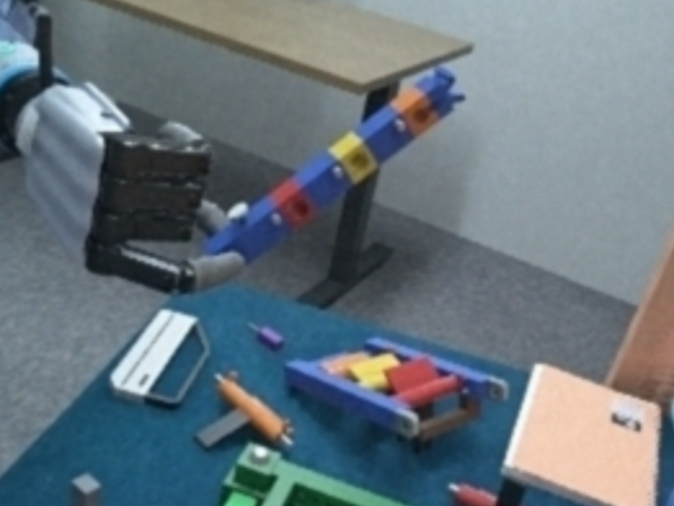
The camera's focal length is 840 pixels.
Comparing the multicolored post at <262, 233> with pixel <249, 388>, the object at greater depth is pixel <249, 388>.
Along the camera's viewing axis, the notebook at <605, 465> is 83.7 centimeters out.
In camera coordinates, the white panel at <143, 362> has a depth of 84.6 centimeters.
